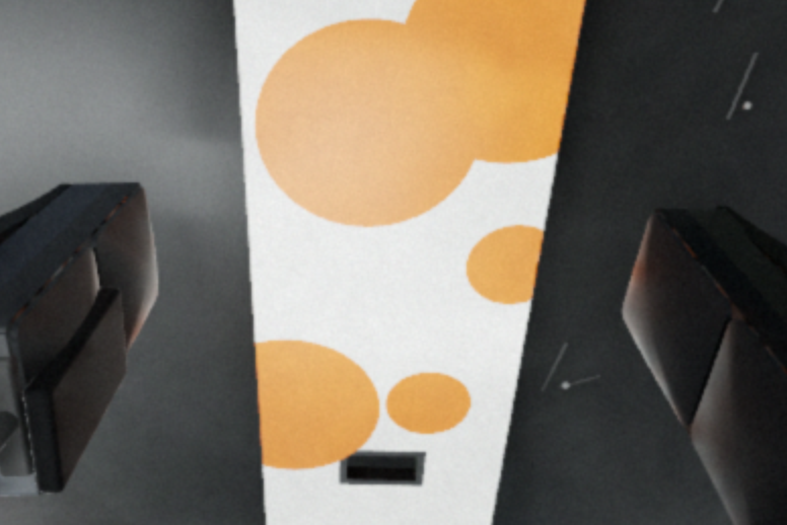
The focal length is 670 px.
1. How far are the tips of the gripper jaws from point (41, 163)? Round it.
3 in
